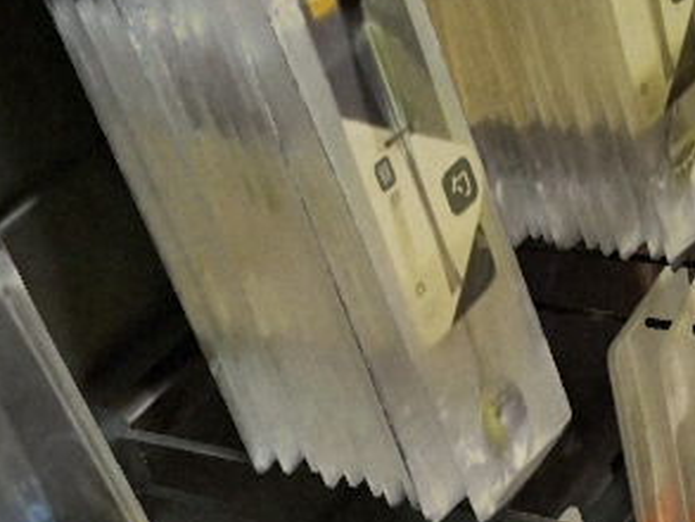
which one closer to camera, the spot at x=492, y=425 or the hanging flat packets at x=290, y=41?
Answer:
The hanging flat packets at x=290, y=41
Does the spot at x=418, y=136 fall at a range of less than 20 centimetres from the camera? Answer yes or no.
Answer:
No
So how far away from us is the spot at x=160, y=67 in this picture? Round it. Say it as you would aloud.
Answer:
Fifty-nine centimetres
which is nearer, the spot at x=141, y=186 or the spot at x=632, y=376
Answer:
The spot at x=141, y=186
The spot at x=632, y=376 and the hanging flat packets at x=290, y=41: distance? Round it. Say it as you would aloud.
Answer:
Thirty-seven centimetres
What's the depth of the spot at x=186, y=250 in this frame? Round it. Say it as you would aloud.
Answer:
Sixty-five centimetres
The spot at x=461, y=145 is less than 37 centimetres from camera, true? Answer yes or no.
Answer:
No
